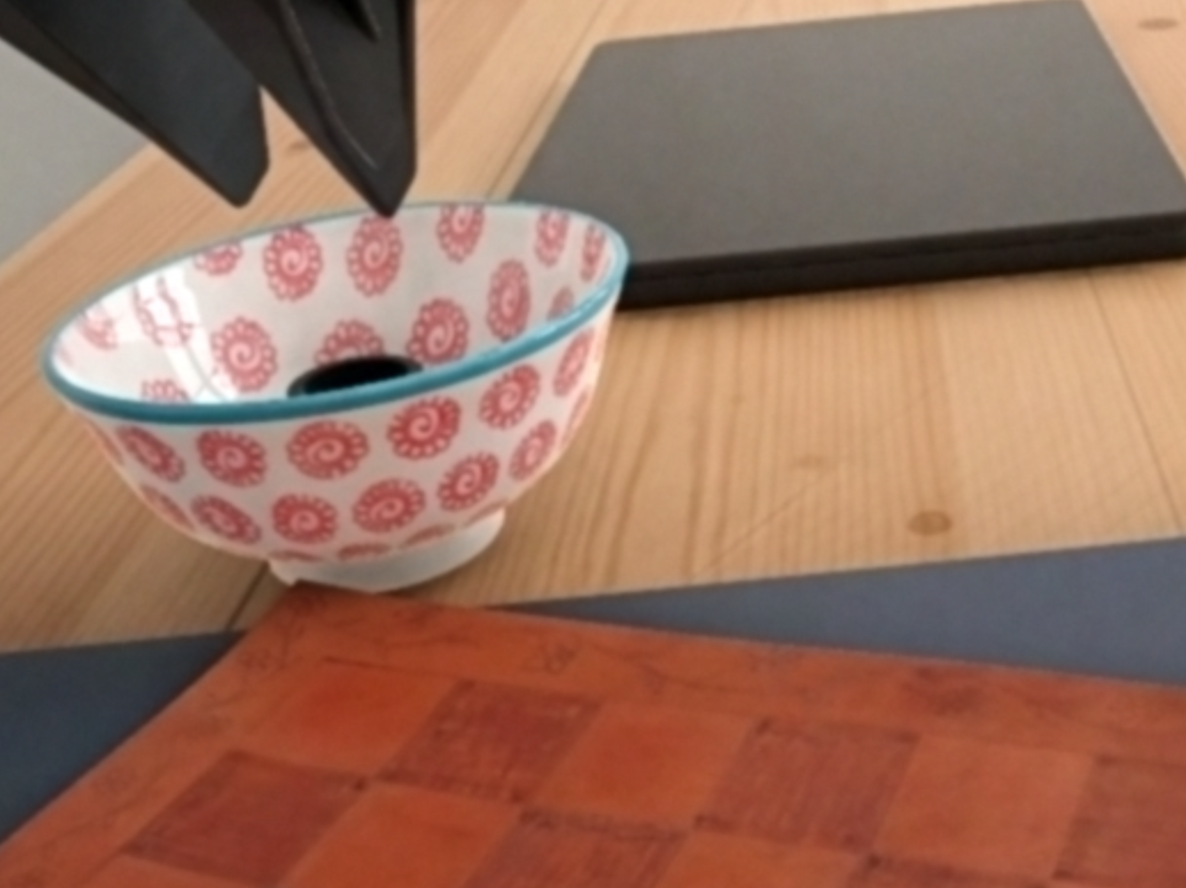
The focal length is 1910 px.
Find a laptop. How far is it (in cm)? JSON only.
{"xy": [776, 134], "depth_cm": 65.3}
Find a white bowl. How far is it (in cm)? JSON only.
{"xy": [262, 483], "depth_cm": 35.6}
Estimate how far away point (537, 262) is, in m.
0.44
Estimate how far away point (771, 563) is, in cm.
39.2
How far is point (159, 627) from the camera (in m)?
0.39
